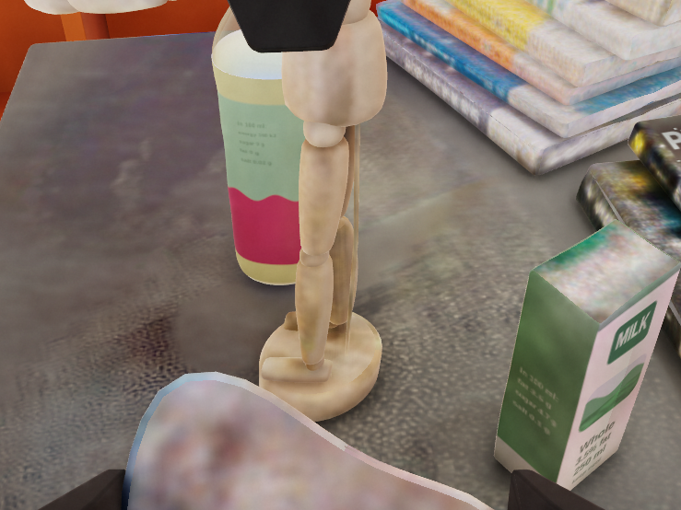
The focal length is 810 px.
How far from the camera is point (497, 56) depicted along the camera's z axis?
25.02 inches

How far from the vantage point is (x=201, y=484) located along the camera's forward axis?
0.385 ft

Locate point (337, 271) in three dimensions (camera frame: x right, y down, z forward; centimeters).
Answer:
(-0.1, 0.8, 40.1)

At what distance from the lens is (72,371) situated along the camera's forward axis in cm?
45.0

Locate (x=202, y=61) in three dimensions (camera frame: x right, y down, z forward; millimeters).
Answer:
(-125, -175, 729)

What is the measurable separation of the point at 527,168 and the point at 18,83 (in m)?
0.44

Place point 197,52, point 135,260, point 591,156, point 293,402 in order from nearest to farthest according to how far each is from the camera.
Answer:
point 293,402 < point 135,260 < point 591,156 < point 197,52

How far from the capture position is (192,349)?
463mm

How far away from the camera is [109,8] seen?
0.26 m

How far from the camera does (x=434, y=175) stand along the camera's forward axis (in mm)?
594

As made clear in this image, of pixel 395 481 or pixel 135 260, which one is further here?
pixel 135 260

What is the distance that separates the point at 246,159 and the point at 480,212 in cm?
19.4

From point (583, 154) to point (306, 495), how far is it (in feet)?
1.74

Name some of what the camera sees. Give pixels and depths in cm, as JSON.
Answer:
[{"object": "blue book", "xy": [425, 32], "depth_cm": 68.1}, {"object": "yellow book", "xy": [574, 62], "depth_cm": 57.8}, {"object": "orange book", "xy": [533, 68], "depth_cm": 60.7}, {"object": "green drink carton", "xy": [557, 411], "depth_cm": 34.4}]

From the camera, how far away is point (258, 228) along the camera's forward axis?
18.43 inches

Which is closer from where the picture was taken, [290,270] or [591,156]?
[290,270]

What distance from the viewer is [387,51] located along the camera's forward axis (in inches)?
28.47
